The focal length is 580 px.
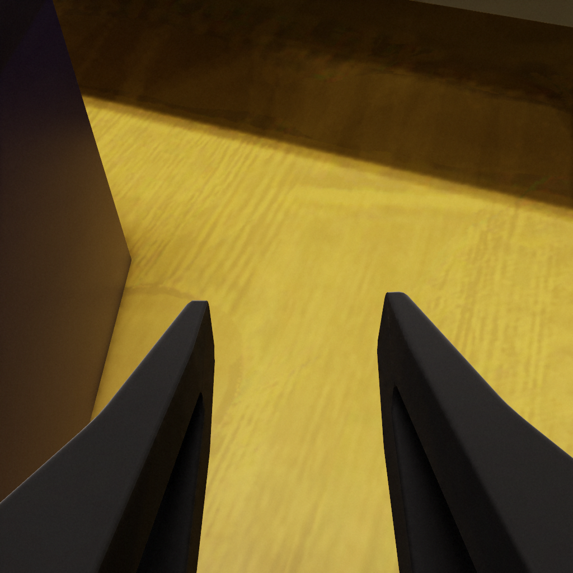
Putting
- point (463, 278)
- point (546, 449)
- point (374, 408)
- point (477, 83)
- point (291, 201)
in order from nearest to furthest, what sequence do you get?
point (546, 449) < point (374, 408) < point (463, 278) < point (291, 201) < point (477, 83)

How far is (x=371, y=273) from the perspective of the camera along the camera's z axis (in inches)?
12.29

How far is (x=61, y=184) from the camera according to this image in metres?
0.220

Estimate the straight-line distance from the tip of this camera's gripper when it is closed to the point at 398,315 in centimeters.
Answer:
2.1

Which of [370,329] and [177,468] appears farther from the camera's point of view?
[370,329]

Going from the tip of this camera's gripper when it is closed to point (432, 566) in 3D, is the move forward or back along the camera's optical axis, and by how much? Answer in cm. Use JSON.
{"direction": "back", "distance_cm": 2.1}

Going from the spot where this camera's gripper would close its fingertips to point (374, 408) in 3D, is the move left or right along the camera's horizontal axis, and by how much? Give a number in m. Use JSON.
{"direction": "right", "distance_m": 0.038}

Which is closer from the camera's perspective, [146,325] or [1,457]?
[1,457]

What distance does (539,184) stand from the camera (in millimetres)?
358

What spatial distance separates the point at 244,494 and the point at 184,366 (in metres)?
0.179

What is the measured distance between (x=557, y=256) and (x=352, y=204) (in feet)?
0.386

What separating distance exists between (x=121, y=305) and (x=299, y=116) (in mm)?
189

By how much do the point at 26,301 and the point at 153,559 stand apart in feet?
0.443

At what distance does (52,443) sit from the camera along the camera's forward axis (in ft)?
0.710

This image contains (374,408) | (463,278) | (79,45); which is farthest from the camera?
(79,45)

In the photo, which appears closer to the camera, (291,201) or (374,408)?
(374,408)

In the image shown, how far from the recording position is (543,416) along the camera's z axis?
0.851 feet

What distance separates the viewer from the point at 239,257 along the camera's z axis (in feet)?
1.049

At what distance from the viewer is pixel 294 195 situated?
1.153 feet

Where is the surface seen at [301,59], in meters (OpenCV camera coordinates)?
(0.011, -0.176, 0.450)

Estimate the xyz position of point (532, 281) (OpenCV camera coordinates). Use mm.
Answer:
(131, -3, 309)

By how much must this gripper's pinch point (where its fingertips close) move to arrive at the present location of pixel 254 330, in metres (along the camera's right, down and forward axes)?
(-0.017, 0.016, 0.190)

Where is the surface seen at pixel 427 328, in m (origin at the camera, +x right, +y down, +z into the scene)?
(0.019, 0.006, 0.079)

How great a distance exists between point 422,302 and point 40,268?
0.184 metres

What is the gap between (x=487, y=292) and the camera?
30.4 cm

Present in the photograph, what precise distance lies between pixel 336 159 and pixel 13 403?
25.2 cm

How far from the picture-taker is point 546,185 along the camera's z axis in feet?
1.174
